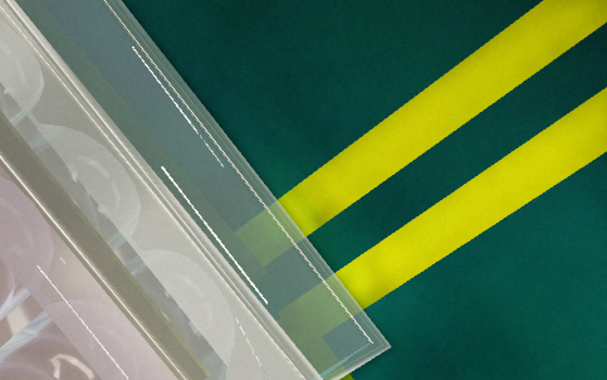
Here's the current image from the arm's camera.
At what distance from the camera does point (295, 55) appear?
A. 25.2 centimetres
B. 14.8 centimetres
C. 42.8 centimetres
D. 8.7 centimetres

A

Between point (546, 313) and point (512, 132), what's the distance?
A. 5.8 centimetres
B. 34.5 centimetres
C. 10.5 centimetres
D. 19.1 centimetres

A

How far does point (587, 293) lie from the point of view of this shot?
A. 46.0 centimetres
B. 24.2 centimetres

B

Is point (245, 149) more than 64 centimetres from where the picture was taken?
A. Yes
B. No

B

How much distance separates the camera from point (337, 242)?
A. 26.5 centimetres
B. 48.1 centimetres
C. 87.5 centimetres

A

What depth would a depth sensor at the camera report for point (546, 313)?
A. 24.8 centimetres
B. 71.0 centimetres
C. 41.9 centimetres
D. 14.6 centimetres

A

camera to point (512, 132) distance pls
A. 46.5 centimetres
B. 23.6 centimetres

B

